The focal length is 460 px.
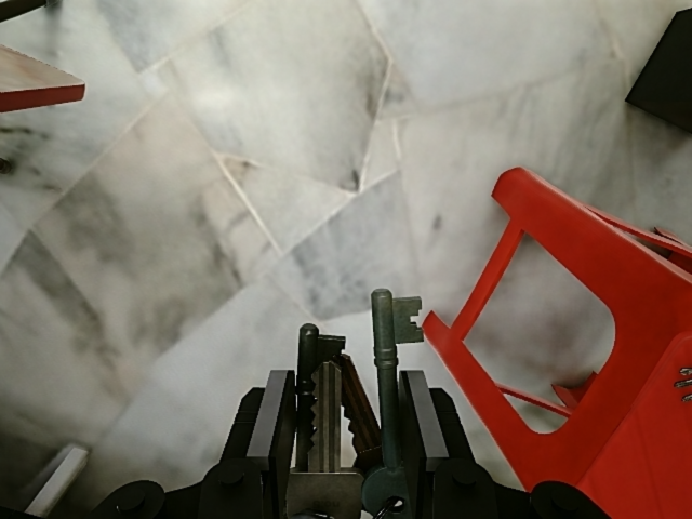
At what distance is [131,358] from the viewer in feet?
2.94

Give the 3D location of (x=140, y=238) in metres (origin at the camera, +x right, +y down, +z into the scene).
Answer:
(-0.367, -0.038, 0.813)

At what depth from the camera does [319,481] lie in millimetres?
140

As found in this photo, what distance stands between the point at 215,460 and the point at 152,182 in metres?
0.60

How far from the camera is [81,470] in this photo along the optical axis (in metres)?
0.96

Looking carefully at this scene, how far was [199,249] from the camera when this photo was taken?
0.82 metres

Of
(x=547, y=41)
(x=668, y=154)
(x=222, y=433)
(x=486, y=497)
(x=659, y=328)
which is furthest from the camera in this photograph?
(x=222, y=433)

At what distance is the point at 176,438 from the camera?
0.96 m

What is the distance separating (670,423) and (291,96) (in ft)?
2.13

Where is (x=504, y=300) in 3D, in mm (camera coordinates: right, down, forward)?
(299, 77, 862)

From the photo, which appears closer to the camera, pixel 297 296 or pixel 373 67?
pixel 373 67

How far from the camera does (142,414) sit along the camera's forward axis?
3.081ft

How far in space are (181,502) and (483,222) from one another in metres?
0.78

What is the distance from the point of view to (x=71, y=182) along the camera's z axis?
779 millimetres

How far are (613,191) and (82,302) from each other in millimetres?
981

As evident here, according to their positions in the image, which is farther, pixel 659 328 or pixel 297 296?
pixel 297 296

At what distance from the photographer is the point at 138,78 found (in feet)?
2.38
